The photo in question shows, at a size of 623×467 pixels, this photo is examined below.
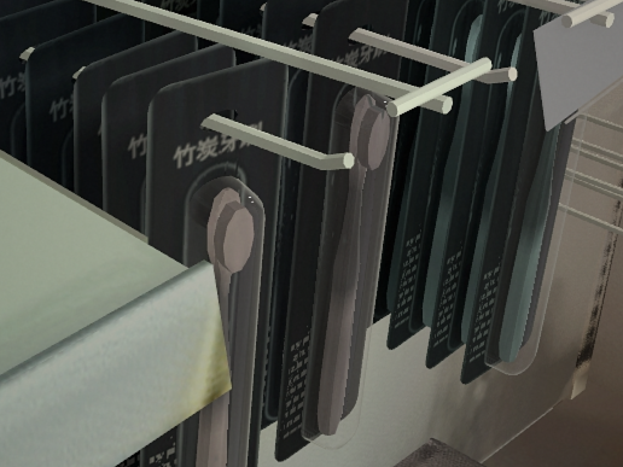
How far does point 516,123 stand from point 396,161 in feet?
0.269

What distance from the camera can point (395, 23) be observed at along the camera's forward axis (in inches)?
21.47

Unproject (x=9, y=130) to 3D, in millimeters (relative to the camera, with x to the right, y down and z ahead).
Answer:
(-110, -37, 521)

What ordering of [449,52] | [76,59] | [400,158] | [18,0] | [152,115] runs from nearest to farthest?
[152,115]
[76,59]
[18,0]
[449,52]
[400,158]

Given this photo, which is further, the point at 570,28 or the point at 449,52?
the point at 449,52

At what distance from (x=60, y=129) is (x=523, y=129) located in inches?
8.27

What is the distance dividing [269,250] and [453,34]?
0.531ft

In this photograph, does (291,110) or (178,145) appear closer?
(178,145)

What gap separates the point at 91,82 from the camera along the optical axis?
18.29 inches

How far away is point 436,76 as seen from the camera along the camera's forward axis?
0.626 m

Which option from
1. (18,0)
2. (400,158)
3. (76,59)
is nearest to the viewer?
(76,59)

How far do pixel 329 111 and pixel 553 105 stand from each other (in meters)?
0.110

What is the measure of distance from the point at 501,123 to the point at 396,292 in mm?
97

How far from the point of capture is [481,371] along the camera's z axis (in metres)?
0.686

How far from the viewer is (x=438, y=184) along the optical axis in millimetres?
670

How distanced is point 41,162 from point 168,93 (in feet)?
0.241

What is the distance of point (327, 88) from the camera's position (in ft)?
1.733

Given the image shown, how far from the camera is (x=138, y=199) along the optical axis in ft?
1.581

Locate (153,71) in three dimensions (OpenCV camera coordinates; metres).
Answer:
(-0.051, -0.052, 0.461)

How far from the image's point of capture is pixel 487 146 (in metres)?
0.640

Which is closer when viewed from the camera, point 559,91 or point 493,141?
point 559,91

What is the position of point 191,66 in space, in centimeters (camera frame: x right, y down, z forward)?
(-3.9, -5.5, 47.2)

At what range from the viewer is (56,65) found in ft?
1.590
